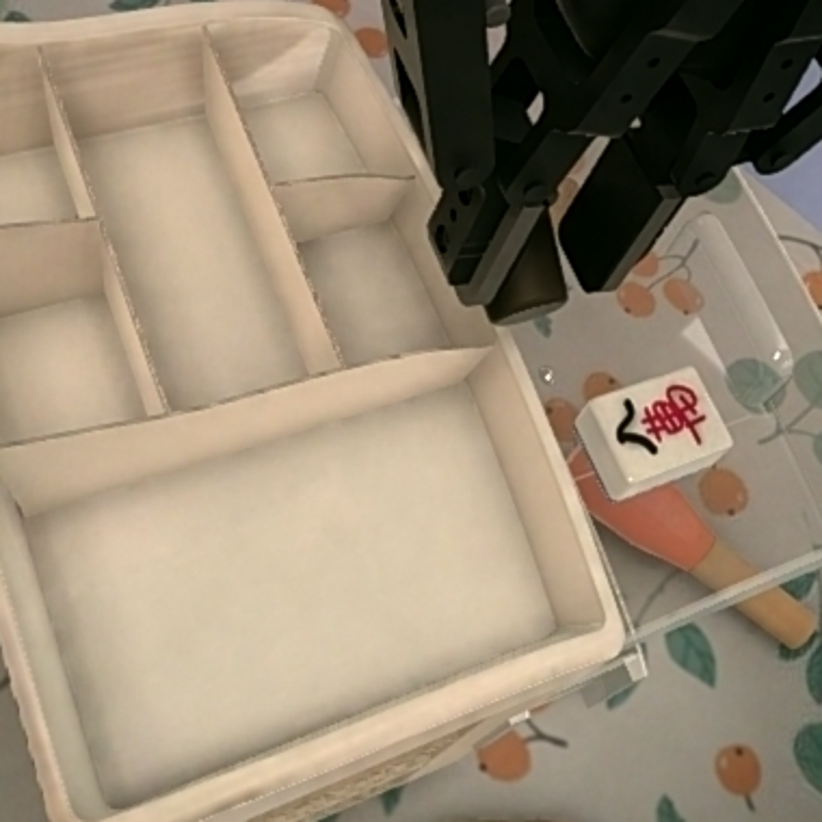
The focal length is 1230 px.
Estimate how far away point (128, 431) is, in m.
0.288
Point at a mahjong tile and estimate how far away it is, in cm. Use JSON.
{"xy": [680, 420], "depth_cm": 41.6}
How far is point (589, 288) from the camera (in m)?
0.298
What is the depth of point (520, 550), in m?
0.336
